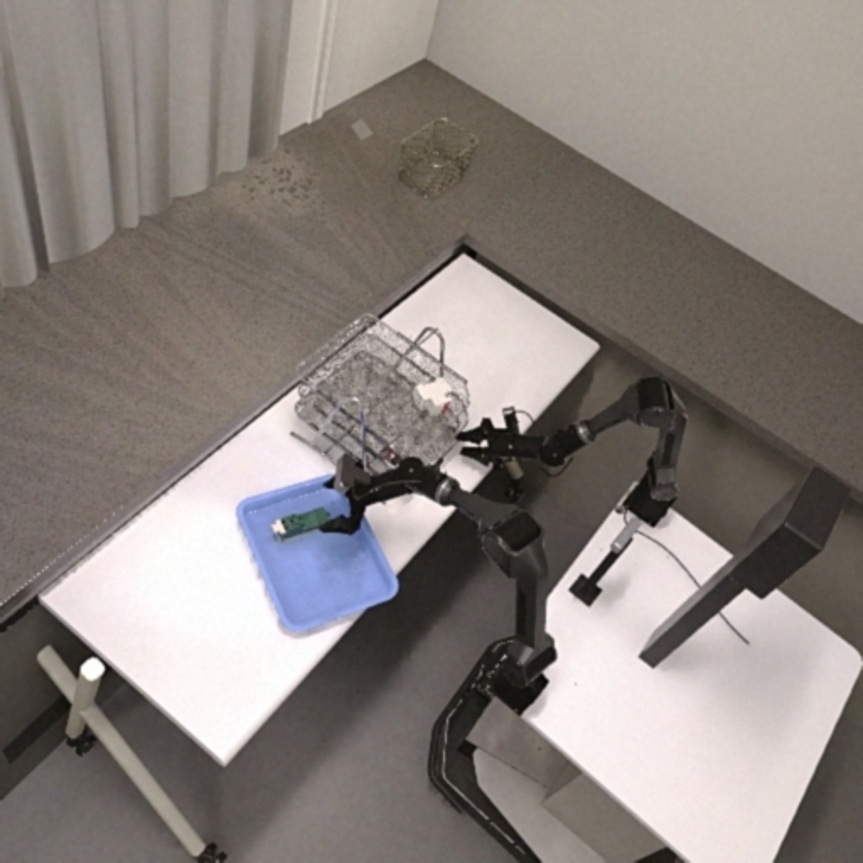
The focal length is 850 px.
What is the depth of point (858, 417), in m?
2.31
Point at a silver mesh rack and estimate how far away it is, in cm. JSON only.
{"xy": [361, 440], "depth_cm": 180.0}
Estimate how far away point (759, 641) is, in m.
1.92
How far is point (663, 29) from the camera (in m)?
2.42
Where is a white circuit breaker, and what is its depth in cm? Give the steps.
Pixel: (442, 398)
Edge pixels: (416, 404), (451, 392)
Size in pixels = sqrt((451 - 416)**2 + (404 - 392)**2) = 37 px
True size ~ 8.2 cm
Distance = focal length * true size / size in pixels = 850 * 8.2 / 37 = 188.4 cm
